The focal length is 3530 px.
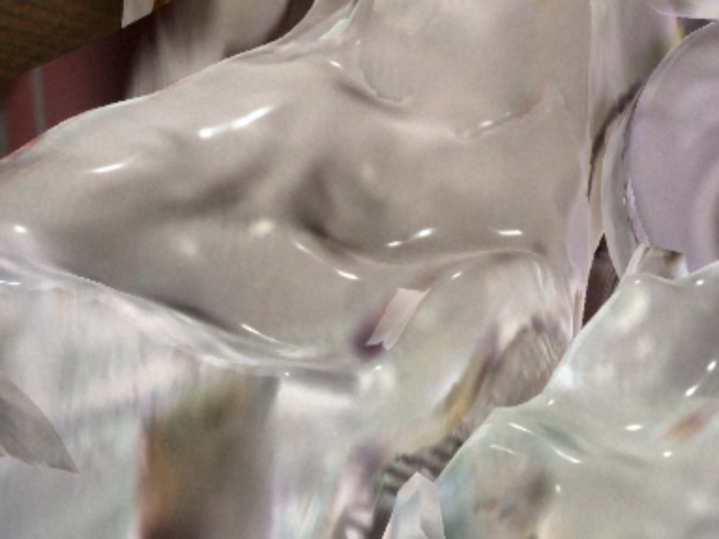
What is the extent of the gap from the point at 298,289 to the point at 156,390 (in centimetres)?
2.9

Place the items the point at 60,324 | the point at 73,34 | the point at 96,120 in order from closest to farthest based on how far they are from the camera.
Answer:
the point at 60,324, the point at 96,120, the point at 73,34

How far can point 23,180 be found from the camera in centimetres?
52.0

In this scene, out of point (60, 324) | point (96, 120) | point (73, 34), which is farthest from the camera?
point (73, 34)

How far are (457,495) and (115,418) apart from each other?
0.171 feet

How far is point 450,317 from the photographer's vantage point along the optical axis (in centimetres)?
51.0

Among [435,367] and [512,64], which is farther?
[512,64]

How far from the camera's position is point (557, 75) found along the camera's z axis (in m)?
0.55

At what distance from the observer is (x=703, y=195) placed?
0.55 meters

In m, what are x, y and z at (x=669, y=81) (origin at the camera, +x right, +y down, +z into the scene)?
(0.049, -0.030, 0.562)

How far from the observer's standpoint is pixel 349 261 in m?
0.52

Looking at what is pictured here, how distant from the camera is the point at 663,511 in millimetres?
488

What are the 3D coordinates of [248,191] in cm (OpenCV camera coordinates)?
(-1.7, -1.2, 52.6)

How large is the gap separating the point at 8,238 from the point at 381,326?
0.06 metres

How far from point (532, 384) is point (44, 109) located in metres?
0.09

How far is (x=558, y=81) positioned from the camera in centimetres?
54.8

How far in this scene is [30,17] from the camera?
574 mm

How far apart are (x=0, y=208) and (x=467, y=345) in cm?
7.1

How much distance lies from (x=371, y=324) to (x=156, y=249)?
0.03m

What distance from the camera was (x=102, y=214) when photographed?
518mm

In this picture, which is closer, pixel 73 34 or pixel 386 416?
pixel 386 416

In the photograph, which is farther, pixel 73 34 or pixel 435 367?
pixel 73 34

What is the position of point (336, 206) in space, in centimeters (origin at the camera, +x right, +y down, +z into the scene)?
(-0.4, -0.9, 53.4)
